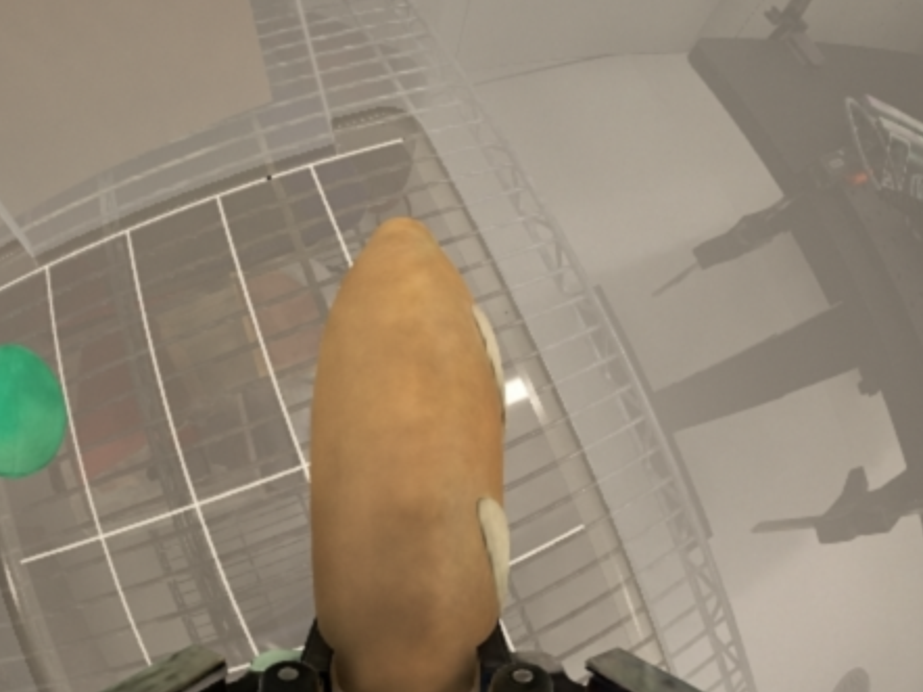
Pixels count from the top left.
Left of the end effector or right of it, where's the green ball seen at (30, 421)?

left

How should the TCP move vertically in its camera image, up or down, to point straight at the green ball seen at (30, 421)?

up

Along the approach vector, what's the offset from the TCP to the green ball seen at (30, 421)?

62 millimetres

